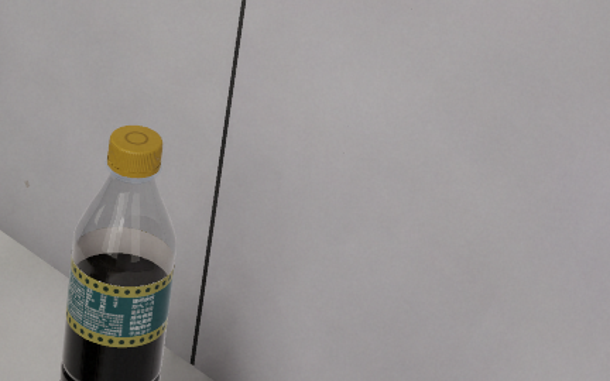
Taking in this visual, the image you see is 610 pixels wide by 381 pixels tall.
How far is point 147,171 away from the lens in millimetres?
1812

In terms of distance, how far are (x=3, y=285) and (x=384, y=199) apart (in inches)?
13.16

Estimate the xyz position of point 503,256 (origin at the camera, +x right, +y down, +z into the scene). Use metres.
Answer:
(0.113, 0.037, 1.822)

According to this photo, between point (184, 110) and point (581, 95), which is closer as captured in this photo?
point (581, 95)

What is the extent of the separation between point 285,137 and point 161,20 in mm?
115

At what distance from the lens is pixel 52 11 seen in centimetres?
203.4

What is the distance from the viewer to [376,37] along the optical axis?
1835 mm

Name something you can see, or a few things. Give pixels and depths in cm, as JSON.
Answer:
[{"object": "cola bottle", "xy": [93, 376], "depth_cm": 187.3}]

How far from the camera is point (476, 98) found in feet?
5.891

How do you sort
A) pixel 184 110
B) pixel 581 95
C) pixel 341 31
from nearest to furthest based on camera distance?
1. pixel 581 95
2. pixel 341 31
3. pixel 184 110

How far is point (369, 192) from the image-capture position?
6.173 ft

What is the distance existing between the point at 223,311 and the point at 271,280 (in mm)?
55

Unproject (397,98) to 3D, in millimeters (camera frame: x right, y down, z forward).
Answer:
(53, -53, 1839)

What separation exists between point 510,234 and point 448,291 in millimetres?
69

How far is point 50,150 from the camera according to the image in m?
2.082

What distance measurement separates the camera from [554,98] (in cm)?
175.5

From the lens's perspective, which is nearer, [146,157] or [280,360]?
[146,157]

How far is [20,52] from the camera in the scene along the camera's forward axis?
207.1 cm
